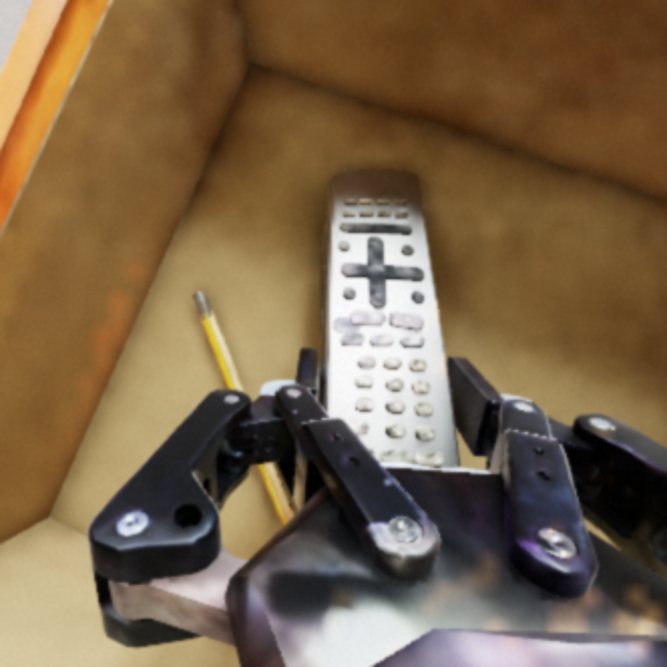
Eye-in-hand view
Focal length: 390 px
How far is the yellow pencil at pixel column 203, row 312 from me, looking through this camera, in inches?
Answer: Roughly 8.6 inches.
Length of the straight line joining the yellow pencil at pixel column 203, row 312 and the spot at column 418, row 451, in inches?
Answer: approx 5.6 inches
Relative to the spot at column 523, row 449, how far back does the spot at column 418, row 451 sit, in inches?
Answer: The spot at column 418, row 451 is farther by 1.8 inches.
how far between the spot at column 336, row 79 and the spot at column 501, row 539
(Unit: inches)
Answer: Just about 9.8 inches.
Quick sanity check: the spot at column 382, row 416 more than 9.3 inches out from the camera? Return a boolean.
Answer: false
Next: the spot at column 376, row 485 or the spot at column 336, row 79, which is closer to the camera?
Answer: I'd say the spot at column 376, row 485.
